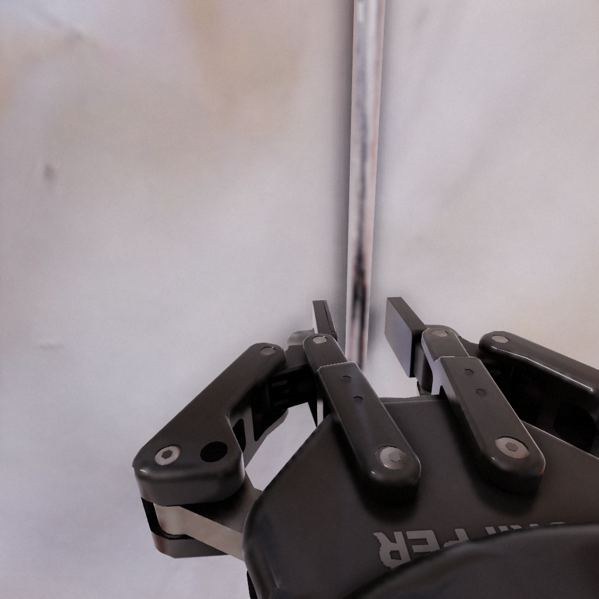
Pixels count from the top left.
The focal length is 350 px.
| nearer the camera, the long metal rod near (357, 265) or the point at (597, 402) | the point at (597, 402) |
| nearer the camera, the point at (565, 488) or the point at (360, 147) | the point at (565, 488) |
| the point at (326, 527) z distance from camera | 0.064 meters |
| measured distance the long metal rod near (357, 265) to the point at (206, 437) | 0.103 meters |
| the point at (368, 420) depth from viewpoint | 0.080 meters |
